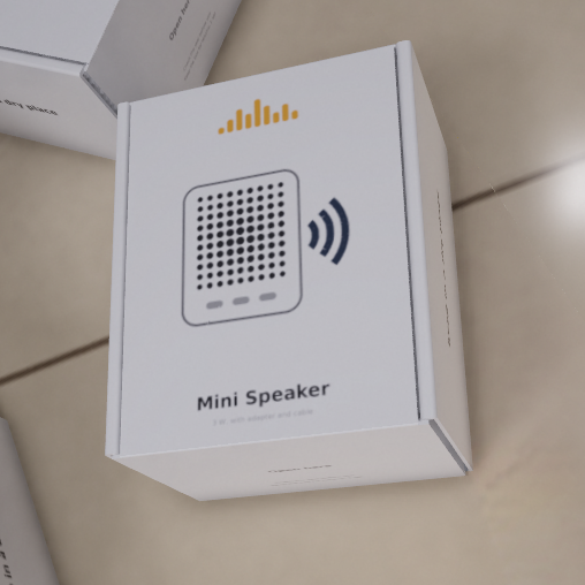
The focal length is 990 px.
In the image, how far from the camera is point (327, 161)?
1.298 feet

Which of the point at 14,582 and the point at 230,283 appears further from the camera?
the point at 14,582

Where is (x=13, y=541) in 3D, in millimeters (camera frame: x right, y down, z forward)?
(-126, 112, 438)

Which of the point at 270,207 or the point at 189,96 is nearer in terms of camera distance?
the point at 270,207

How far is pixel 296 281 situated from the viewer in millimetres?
380

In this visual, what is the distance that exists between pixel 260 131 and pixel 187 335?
90mm

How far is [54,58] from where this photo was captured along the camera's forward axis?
464 mm

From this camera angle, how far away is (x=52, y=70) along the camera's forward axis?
461 mm

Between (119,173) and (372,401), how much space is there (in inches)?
6.08

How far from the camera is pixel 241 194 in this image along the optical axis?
0.40 metres

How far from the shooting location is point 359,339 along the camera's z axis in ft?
1.19

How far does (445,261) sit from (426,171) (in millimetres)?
41

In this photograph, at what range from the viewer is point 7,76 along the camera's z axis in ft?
1.60

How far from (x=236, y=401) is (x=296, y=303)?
44 millimetres

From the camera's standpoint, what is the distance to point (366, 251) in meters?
0.38

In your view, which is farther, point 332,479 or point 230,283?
point 332,479

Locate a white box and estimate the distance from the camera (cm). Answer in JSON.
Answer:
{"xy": [339, 355], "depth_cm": 36.2}

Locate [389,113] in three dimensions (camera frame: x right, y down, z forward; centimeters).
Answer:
(3.8, -6.9, 39.5)
